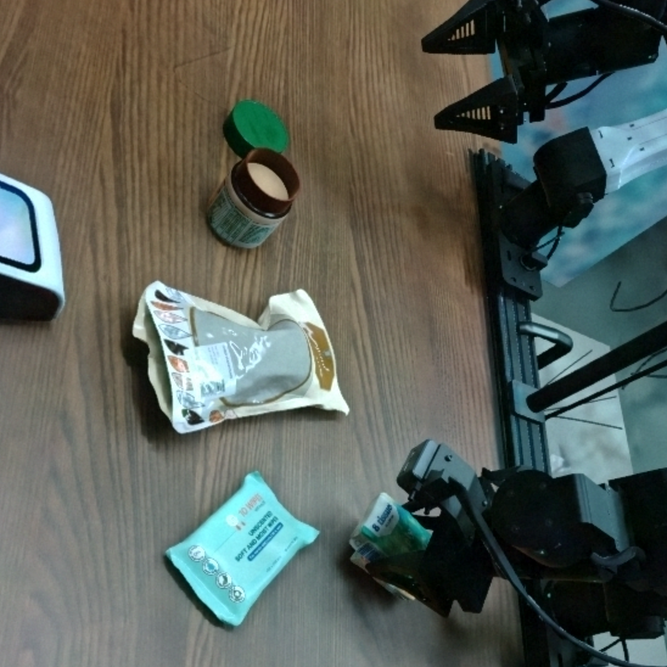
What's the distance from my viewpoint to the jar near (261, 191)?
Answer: around 30.3 inches
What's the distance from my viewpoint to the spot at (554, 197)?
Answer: around 37.7 inches
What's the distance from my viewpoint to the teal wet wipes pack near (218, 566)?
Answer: around 24.7 inches
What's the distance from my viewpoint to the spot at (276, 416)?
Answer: around 29.8 inches
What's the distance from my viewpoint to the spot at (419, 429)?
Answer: around 33.7 inches
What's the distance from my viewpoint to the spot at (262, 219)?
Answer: around 31.1 inches
